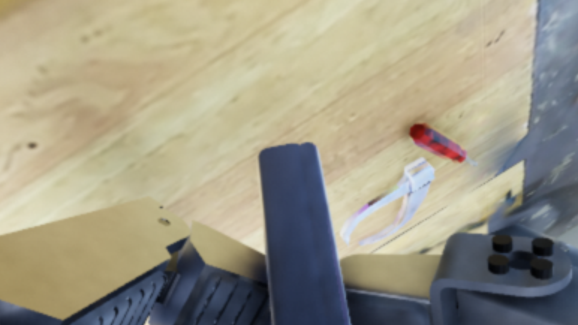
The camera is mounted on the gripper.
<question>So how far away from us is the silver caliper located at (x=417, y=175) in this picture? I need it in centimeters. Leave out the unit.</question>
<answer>26.0</answer>
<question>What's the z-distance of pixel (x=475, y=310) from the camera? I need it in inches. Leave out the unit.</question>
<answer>3.9</answer>
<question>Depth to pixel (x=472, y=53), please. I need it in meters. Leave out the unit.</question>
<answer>0.213</answer>
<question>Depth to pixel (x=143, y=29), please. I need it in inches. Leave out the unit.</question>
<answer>5.4</answer>
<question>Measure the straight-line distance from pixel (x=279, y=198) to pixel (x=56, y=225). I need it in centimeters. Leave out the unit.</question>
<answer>4.3</answer>
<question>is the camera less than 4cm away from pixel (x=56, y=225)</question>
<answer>No.</answer>
